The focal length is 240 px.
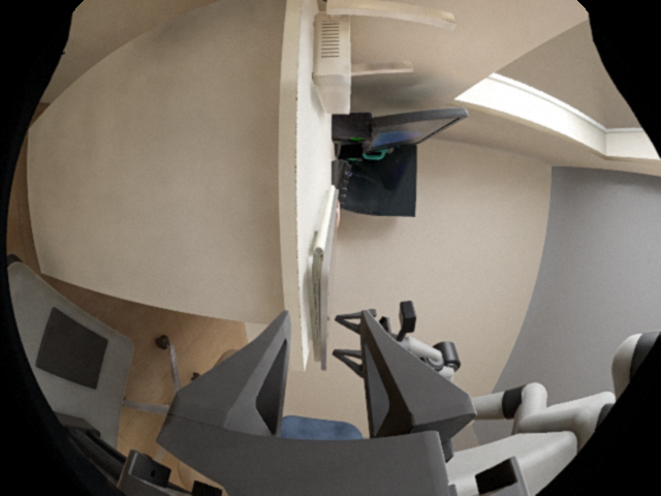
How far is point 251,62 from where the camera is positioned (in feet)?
0.602

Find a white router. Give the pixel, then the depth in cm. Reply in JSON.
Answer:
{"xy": [327, 63], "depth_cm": 20.2}

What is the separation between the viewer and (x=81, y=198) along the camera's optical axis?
0.238m

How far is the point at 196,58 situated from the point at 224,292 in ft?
0.907

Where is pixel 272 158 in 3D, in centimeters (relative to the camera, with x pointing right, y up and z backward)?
(-5.5, 8.4, -21.2)

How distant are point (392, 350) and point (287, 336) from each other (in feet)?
0.185

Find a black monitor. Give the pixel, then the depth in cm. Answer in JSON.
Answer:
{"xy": [412, 120], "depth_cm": 50.9}

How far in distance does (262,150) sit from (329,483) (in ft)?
0.773

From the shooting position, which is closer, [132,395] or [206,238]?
[206,238]

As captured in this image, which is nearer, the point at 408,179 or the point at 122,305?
the point at 122,305

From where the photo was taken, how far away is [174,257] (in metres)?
0.249

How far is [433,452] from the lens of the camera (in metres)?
0.036

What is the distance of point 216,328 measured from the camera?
4.575 feet

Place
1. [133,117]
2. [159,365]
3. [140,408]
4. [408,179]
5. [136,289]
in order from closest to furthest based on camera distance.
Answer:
[133,117], [136,289], [140,408], [159,365], [408,179]

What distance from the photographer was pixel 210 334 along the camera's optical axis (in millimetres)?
1310

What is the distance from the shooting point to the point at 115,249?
256 mm

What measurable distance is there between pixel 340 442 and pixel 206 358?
1546mm

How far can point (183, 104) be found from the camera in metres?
0.198

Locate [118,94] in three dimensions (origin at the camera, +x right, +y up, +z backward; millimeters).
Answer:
(-294, 213, -191)

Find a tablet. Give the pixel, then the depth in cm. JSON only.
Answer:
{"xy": [331, 243], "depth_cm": 25.4}

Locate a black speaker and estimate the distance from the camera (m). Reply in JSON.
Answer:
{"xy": [358, 125], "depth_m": 0.533}
